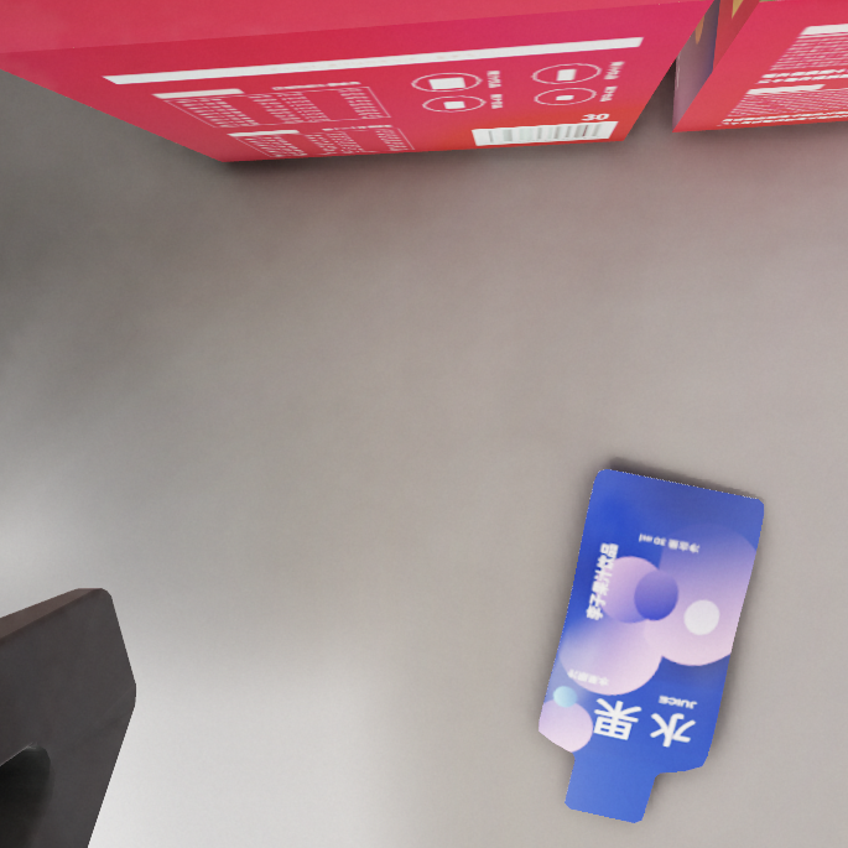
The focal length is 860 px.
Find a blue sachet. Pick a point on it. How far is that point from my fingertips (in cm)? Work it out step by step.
Where the fingertips would meet: at (534, 640), depth ≈ 8.5 cm
Blue sachet: at (634, 561), depth ≈ 31.6 cm
Forward = object depth - fingertip depth = 31.6 - 8.5 = 23.1 cm
Right of the fingertips ≈ 3.5 cm
Down from the fingertips ≈ 2.6 cm
Distance = √(forward² + right² + down²) = √(23.1² + 3.5² + 2.6²) = 23.5 cm
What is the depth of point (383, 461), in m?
0.32
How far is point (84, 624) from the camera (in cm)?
7.8
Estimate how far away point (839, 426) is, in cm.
32.0
